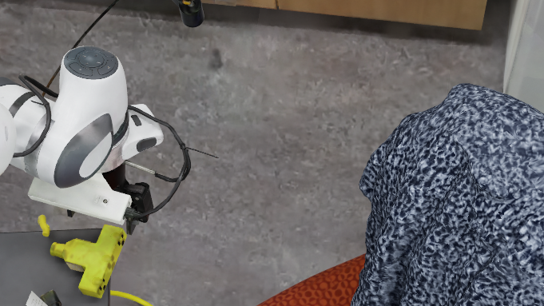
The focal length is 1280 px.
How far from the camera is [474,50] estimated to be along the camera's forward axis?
290.7 cm

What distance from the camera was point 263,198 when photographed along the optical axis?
2801 mm

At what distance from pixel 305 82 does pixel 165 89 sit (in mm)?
318

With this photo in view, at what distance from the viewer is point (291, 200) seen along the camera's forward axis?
9.169ft

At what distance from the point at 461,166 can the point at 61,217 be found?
1309 mm

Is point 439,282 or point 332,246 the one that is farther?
point 332,246

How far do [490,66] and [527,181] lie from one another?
4.114 ft

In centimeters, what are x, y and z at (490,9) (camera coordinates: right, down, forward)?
(50.3, -32.9, 294.4)

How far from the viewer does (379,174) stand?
184.3cm

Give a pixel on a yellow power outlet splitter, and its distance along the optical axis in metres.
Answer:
(99,268), 1.919 metres

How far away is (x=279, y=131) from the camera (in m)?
2.86

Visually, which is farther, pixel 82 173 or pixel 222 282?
pixel 222 282

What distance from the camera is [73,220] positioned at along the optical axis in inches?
110.51

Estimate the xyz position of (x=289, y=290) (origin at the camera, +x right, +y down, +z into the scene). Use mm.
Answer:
(30, 235, 2203)

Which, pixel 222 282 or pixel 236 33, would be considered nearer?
pixel 222 282

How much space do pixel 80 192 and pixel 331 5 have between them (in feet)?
3.95

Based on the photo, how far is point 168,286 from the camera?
273.8cm

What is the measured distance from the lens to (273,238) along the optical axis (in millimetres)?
2765

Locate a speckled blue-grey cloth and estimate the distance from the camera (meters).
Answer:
(457,301), 1.740 meters
